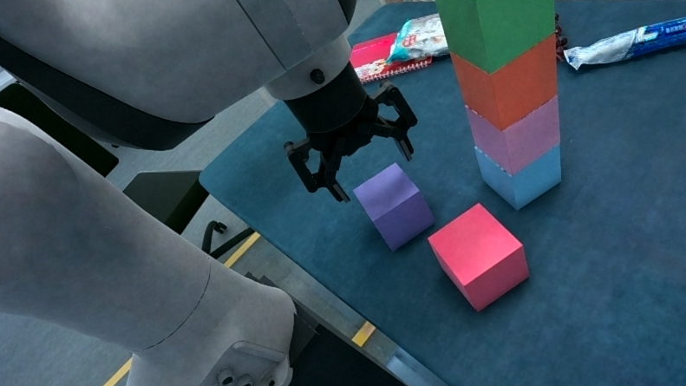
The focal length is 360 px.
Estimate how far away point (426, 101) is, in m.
0.678
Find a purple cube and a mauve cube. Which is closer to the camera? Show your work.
Purple cube: at (388, 200), depth ~ 45.5 cm
Mauve cube: at (519, 141), depth ~ 38.7 cm
Compare the depths: 38.7 < 45.5
Closer to the camera: mauve cube
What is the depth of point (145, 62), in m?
0.170
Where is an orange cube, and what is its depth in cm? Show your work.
Location: (527, 91)
Opposite edges: (462, 93), (556, 77)
Span in pixels = sqrt((556 - 462)**2 + (93 - 77)**2) = 95 px
Physical span ~ 9.5 cm
Distance from the camera = focal length * physical span / span in pixels = 360 * 9.5 / 95 = 36.0 cm
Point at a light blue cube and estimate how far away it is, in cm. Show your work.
Location: (551, 171)
Opposite edges: (483, 179), (560, 176)
Span in pixels = sqrt((560 - 483)**2 + (179 - 176)**2) = 77 px
Physical span ~ 9.8 cm
Distance from the camera = focal length * physical span / span in pixels = 360 * 9.8 / 77 = 45.8 cm
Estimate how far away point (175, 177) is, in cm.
137.8
